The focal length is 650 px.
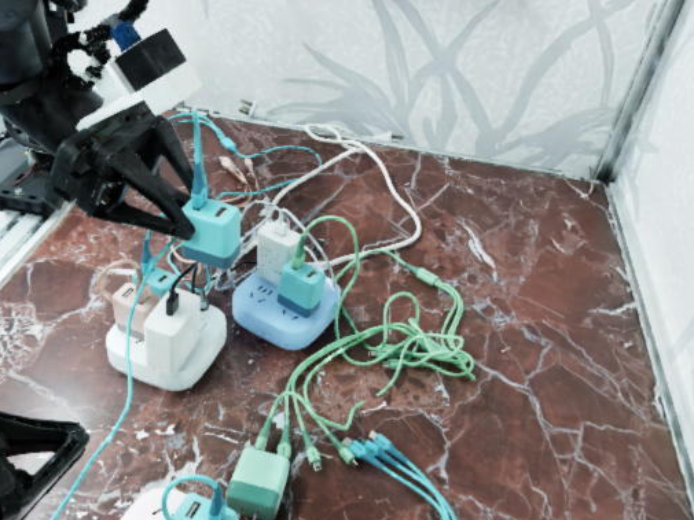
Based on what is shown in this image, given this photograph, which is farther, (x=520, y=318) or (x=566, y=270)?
(x=566, y=270)

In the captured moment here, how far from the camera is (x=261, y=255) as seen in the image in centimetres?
68.8

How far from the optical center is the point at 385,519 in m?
0.544

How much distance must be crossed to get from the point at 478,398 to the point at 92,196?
40.7 cm

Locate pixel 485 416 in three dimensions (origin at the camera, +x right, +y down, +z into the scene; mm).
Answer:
(132, 150, 637)

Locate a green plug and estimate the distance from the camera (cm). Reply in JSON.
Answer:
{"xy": [246, 491], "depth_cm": 51.8}

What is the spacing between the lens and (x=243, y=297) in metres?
0.682

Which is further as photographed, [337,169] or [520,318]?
[337,169]

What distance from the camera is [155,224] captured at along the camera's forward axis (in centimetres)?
48.4

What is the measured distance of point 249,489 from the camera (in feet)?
1.705

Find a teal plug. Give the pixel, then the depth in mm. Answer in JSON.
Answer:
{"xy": [217, 222], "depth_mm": 474}

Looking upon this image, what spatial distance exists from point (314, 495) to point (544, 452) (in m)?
0.218

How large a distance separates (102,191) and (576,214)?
2.238 feet

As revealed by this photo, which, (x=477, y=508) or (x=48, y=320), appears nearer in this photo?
(x=477, y=508)

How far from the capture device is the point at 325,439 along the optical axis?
0.596 m

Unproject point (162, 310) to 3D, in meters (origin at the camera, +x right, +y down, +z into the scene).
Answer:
(-0.163, 0.045, 0.574)

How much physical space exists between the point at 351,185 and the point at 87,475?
527 millimetres

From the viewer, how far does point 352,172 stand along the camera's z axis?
95.4 cm

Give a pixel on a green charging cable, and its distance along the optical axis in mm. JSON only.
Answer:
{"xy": [451, 290], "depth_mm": 770}

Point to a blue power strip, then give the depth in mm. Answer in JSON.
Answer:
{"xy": [249, 298], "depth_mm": 682}

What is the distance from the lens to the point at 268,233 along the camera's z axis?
672mm
